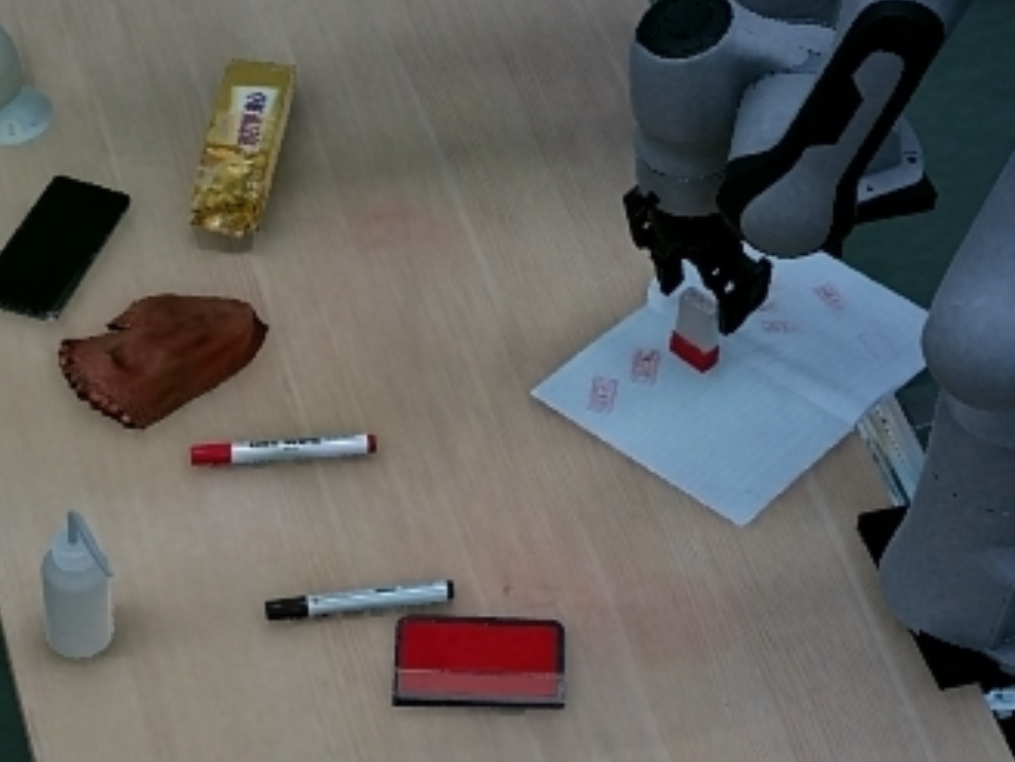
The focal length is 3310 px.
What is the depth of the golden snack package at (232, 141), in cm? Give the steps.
Actual span ≈ 6.3 cm
Edge pixels: (207, 135), (277, 154)
Span in pixels = sqrt((277 - 207)^2 + (154 - 135)^2) = 73 px
Distance = focal length * actual span / span in pixels = 3310 * 6.3 / 73 = 285.7 cm
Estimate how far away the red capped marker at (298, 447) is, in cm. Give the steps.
Actual span ≈ 11.6 cm
Edge pixels: (231, 452), (376, 443)
Span in pixels = sqrt((376 - 231)^2 + (452 - 443)^2) = 145 px
Distance = focal length * actual span / span in pixels = 3310 * 11.6 / 145 = 264.8 cm
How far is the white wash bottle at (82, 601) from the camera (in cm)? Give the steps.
Actual span ≈ 5.0 cm
Edge pixels: (43, 604), (110, 600)
Span in pixels = sqrt((110 - 43)^2 + (604 - 600)^2) = 67 px
Distance = focal length * actual span / span in pixels = 3310 * 5.0 / 67 = 247.0 cm
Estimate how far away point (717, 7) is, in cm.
239.4
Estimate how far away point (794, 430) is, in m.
2.675
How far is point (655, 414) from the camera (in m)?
2.687
